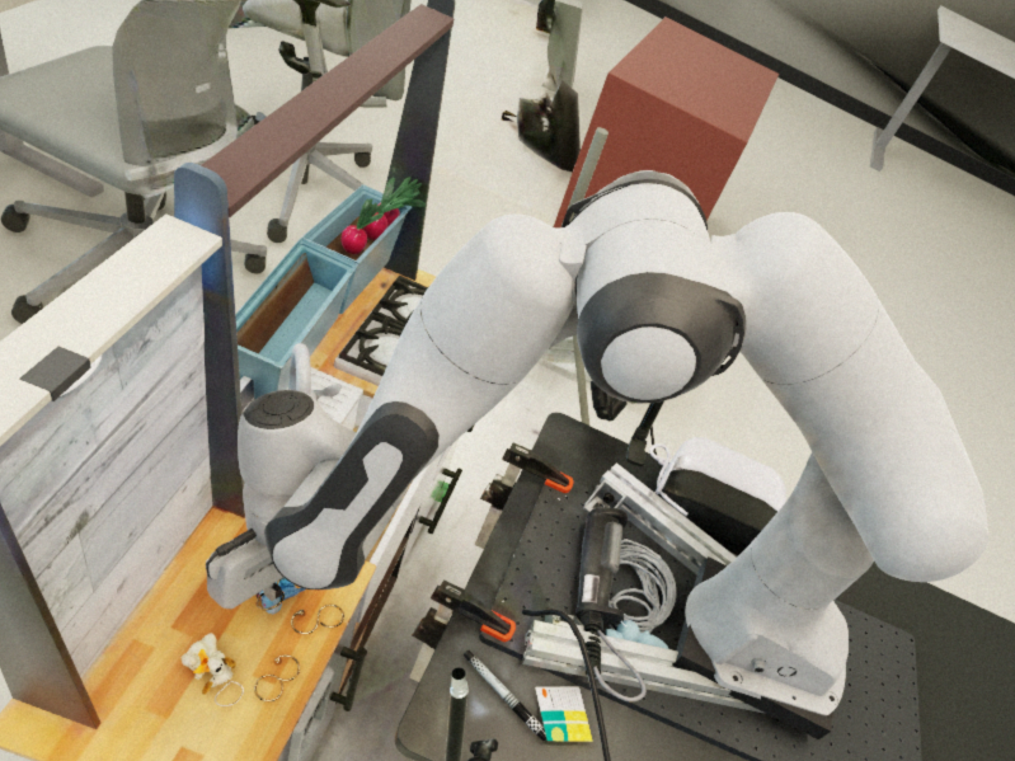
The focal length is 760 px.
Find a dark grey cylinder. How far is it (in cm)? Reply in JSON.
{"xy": [601, 545], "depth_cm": 101.6}
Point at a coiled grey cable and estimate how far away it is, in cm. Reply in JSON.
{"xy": [662, 611], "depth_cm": 101.3}
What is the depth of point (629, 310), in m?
0.519
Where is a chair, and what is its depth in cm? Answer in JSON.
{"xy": [98, 92], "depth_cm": 180.6}
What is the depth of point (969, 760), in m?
1.053
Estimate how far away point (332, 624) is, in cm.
105.1
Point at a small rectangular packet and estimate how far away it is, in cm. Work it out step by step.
Location: (558, 701)
Edge pixels: (557, 687), (569, 740)
Apparent span = sqrt((569 - 557)^2 + (740 - 687)^2) = 54 px
Actual span ≈ 6.6 cm
Distance from the camera = focal length * actual span / apparent span = 760 * 6.6 / 54 = 92.9 cm
